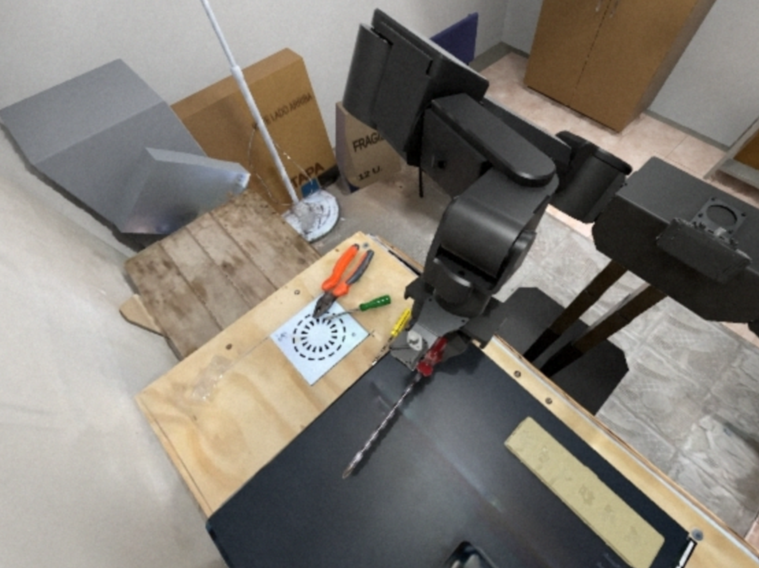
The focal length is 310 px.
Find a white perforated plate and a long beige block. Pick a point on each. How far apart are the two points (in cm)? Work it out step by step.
White perforated plate: at (308, 338), depth ≈ 65.5 cm
Long beige block: at (577, 485), depth ≈ 35.5 cm
Offset in the image plane ≈ 45.0 cm
Depth offset = 65.5 - 35.5 = 30.0 cm
Distance = √(offset in the image plane² + depth offset²) = √(45.0² + 30.0²) = 54.1 cm
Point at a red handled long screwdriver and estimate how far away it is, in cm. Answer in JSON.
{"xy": [440, 342], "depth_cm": 38.3}
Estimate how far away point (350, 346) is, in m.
0.645
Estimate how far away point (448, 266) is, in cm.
27.5
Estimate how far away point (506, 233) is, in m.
0.234
